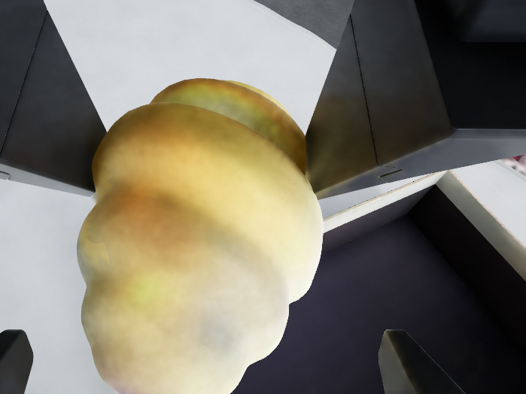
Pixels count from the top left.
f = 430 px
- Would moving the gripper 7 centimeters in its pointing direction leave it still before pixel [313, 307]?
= Yep
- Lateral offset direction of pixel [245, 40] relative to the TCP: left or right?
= right
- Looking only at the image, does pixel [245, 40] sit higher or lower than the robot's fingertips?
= Higher
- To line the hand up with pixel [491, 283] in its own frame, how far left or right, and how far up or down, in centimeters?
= 19 right and 15 down
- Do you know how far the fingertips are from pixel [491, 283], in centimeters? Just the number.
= 29
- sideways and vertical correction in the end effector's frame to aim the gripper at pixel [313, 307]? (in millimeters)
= 60 right and 148 down
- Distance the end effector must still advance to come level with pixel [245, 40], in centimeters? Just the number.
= 42
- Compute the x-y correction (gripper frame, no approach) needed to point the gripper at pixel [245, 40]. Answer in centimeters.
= 2 right and 3 down
